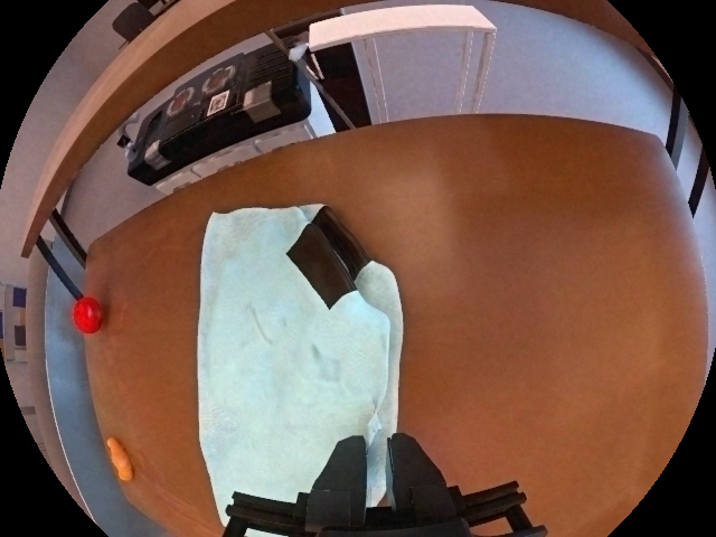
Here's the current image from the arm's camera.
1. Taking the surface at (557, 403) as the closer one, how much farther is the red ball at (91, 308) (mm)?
Roughly 67mm farther from the camera.
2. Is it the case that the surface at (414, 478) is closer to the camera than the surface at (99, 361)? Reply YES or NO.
YES
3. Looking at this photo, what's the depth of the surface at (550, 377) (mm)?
Estimated at 111mm.
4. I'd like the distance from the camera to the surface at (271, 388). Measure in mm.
It's about 133mm away.
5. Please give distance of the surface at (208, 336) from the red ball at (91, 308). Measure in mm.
That's roughly 206mm.
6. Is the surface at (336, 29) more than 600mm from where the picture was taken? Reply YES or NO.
NO
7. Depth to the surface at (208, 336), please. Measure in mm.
The depth is 152mm.
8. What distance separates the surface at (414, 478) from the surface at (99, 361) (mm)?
That's roughly 393mm.
